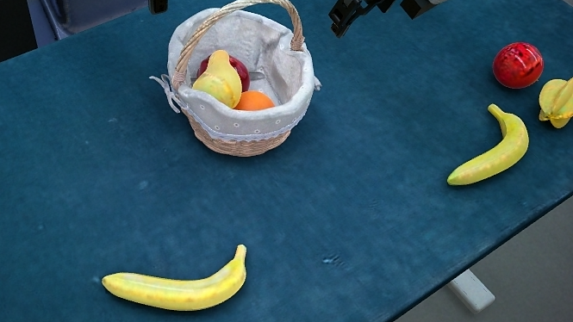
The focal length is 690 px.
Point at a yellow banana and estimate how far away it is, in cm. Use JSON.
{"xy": [138, 287], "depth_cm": 87.6}
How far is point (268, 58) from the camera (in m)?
1.094
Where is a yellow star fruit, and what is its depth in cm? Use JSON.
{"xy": [557, 112], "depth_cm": 110.1}
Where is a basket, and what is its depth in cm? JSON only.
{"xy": [240, 30], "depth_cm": 108.3}
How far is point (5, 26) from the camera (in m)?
1.291
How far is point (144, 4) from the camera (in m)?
1.468
